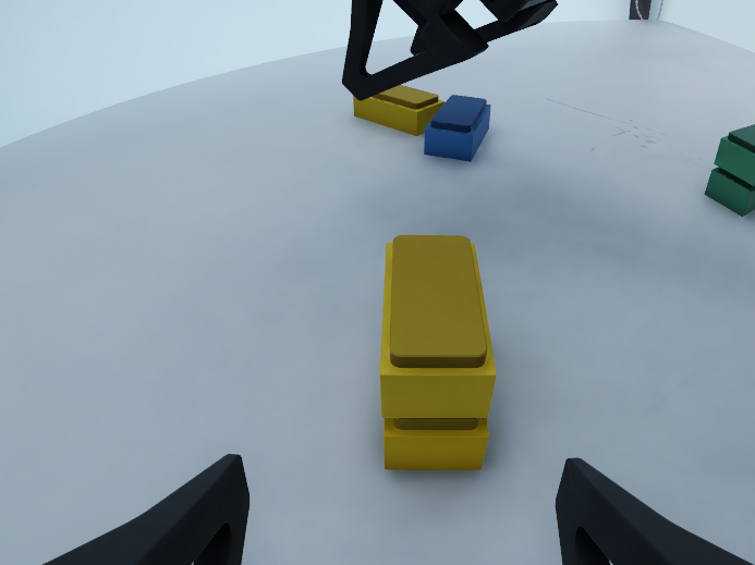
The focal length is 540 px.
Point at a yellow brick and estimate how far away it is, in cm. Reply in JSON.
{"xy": [415, 351], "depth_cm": 14.5}
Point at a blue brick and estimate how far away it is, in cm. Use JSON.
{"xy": [470, 121], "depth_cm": 33.1}
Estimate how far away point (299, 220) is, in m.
0.285
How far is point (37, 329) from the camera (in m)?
0.221
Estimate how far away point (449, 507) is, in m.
0.160
